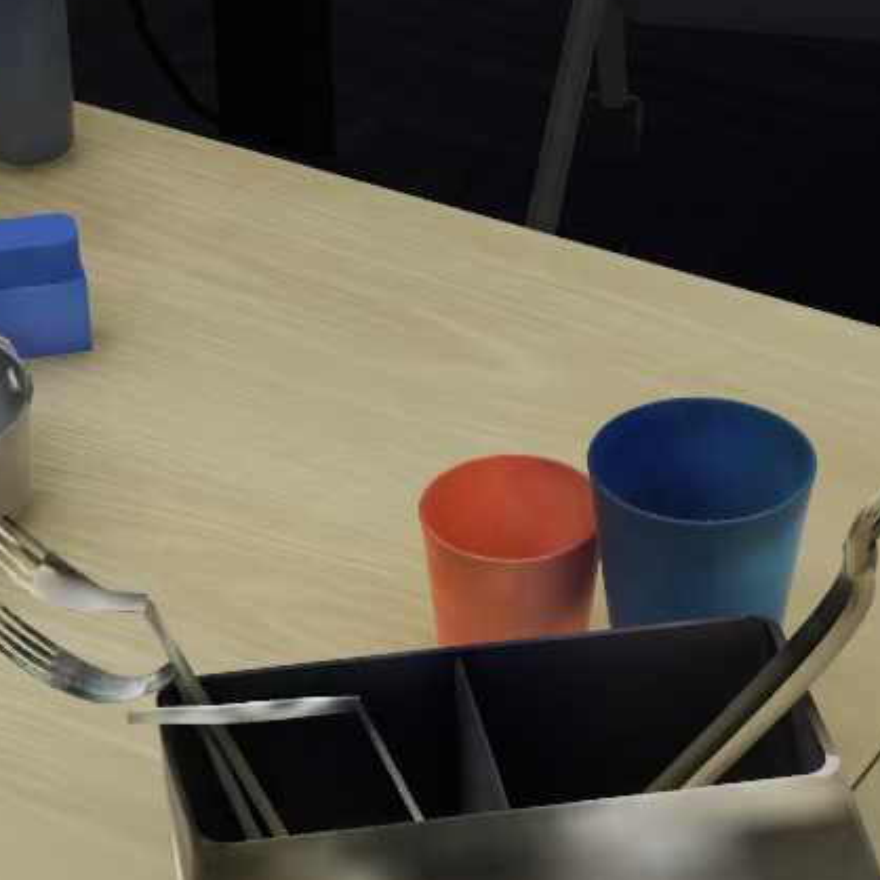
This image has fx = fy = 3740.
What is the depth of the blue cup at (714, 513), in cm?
142.2
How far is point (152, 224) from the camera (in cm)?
182.9
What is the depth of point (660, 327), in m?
1.745
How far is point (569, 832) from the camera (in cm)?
128.8
